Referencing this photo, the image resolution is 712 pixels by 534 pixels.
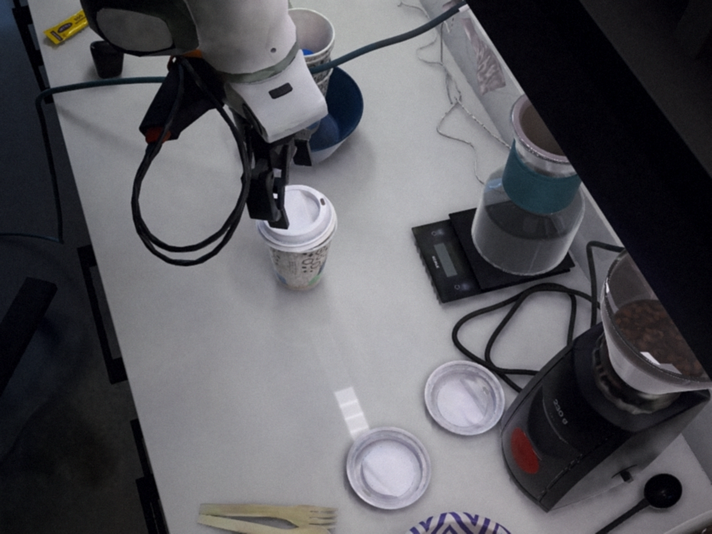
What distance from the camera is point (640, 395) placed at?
2.483 ft

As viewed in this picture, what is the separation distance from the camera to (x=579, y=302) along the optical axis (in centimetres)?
108.7

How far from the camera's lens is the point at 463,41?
1.26 m

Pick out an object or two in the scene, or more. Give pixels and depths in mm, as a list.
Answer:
- black coffee scoop (654,489): 956 mm
- white lid (450,397): 1003 mm
- black coffee scale (468,276): 1079 mm
- black coffee grinder (616,413): 778 mm
- wooden utensils (298,512): 917 mm
- glass coffee carafe (526,232): 1000 mm

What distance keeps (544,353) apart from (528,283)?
10.1 cm

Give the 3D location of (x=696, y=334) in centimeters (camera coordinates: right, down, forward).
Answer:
(14.2, 2.8, 35.6)

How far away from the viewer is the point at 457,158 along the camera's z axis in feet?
3.94

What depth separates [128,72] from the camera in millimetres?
1251

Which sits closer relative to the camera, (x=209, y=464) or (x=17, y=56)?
(x=209, y=464)

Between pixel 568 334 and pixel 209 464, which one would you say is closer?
pixel 209 464

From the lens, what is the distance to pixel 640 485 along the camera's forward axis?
37.84 inches

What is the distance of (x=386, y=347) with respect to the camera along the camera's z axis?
1.03 m

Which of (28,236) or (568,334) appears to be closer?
(568,334)

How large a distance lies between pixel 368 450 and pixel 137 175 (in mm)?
407

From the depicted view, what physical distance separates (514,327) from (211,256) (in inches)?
17.47

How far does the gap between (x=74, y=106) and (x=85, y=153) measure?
0.297 feet

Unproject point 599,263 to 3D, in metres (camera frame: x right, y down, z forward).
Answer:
(0.305, -0.004, 1.066)

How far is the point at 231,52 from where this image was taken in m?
0.73
